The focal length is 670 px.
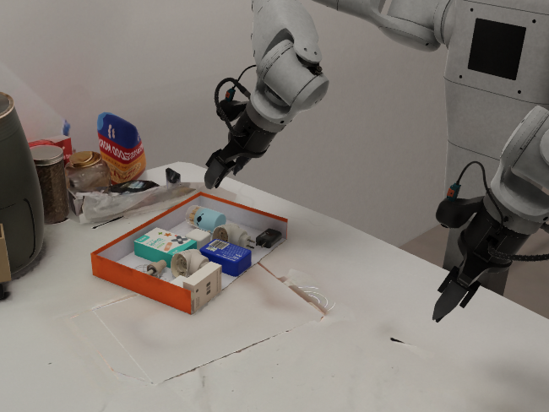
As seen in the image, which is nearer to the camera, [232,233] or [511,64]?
[511,64]

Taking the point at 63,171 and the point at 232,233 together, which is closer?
the point at 232,233

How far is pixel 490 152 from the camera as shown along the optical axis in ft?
3.766

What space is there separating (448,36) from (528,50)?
0.495 feet

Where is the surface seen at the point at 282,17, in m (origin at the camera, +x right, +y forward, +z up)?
(0.013, 1.092, 0.304)

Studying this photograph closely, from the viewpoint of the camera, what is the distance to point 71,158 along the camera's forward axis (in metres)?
1.440

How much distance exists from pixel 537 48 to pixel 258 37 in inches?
17.52

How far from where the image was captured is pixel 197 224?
1365 millimetres

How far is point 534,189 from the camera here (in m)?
0.822

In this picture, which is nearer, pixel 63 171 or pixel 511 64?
pixel 511 64

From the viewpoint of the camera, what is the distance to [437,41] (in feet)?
3.989

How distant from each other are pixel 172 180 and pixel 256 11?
45.9 cm

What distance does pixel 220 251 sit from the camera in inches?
49.11

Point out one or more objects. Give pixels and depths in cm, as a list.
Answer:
- white carton (204, 288): 113.4 cm

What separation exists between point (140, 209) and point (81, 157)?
6.65 inches

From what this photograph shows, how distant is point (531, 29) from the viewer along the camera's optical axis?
1027mm

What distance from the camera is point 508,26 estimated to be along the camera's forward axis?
41.39 inches

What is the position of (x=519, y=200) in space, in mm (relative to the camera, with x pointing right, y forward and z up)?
(287, 786, 6)
